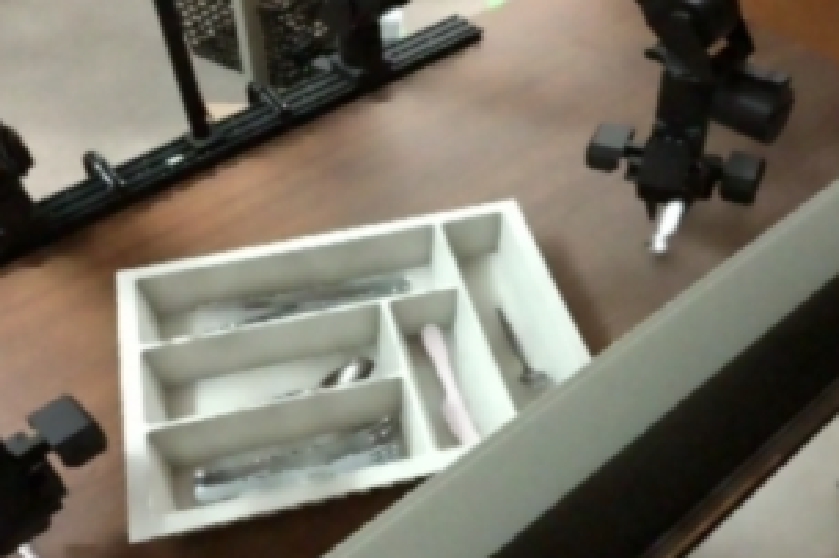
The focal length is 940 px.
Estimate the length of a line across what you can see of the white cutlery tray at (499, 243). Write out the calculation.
Physical size ~ 43.2 cm
Edge pixels: (124, 408), (574, 325)
Apparent size = sqrt((574 - 124)**2 + (408 - 325)**2) = 458 px
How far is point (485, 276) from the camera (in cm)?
105.1
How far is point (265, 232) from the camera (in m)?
1.099
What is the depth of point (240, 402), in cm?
92.7
